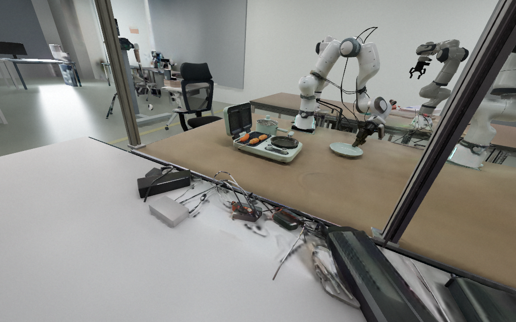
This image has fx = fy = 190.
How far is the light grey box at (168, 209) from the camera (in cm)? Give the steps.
Actual size ≈ 7.0 cm
Edge pixels: (162, 219), (175, 201)
Size in pixels = √((175 − 162)² + (219 − 201)²) = 22 px
Distance from the camera = focal length × actual size ÷ size in pixels = 190 × 7.0 ÷ 22 = 60.5 cm
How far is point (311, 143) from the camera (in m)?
1.315
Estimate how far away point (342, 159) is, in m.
1.120
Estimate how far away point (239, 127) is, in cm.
116.7
